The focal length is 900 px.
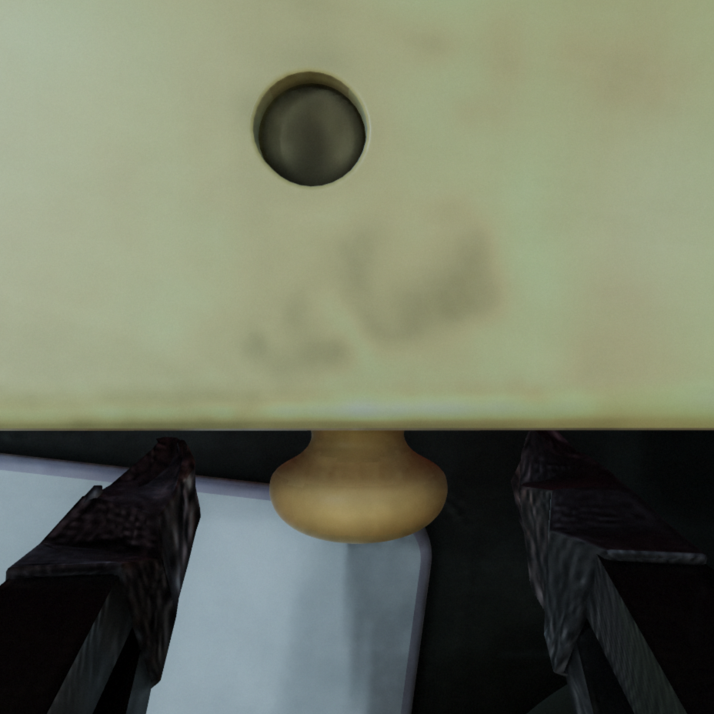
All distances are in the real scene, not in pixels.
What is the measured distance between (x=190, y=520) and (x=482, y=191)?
0.238 ft

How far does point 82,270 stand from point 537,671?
0.148 meters

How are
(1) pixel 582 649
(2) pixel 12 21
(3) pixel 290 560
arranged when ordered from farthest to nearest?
1. (3) pixel 290 560
2. (1) pixel 582 649
3. (2) pixel 12 21

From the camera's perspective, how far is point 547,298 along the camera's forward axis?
0.068 m

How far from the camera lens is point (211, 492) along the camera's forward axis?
0.570ft

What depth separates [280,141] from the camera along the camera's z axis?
0.070 m

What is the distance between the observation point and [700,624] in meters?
0.087

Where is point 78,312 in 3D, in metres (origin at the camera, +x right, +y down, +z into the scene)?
(-0.021, -0.003, 0.067)

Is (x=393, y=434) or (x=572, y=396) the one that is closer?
(x=572, y=396)

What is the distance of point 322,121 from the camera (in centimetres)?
7.0

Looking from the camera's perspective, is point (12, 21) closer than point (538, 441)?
Yes

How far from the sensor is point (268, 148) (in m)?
0.070

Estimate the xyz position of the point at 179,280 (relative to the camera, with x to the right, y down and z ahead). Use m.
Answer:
(-0.013, -0.006, 0.067)

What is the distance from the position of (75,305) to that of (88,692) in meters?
0.043

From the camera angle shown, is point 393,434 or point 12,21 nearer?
point 12,21

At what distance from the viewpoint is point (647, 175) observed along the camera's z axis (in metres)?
0.067

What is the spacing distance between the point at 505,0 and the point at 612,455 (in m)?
0.130

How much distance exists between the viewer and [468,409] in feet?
0.225

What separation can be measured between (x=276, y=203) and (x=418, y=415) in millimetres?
19

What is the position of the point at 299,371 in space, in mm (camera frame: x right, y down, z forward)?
(-4, 1, 68)

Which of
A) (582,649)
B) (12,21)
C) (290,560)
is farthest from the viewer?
(290,560)

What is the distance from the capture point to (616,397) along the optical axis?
68 millimetres
